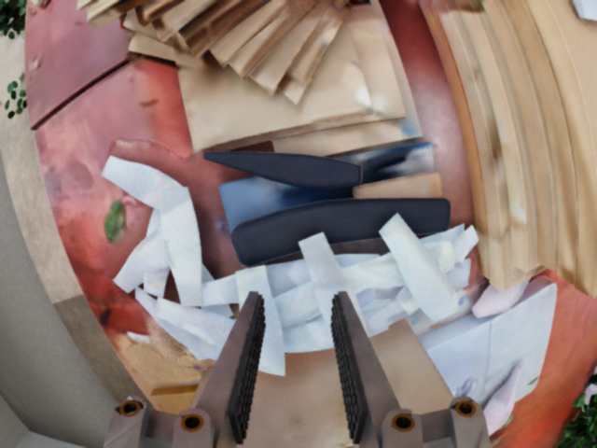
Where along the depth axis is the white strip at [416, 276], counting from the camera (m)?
0.152 m
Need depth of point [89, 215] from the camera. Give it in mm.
187 mm
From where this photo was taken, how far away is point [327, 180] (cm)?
15.8 cm
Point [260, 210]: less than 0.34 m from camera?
yes
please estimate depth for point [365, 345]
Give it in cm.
9.3 cm
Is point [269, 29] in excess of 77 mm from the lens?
yes
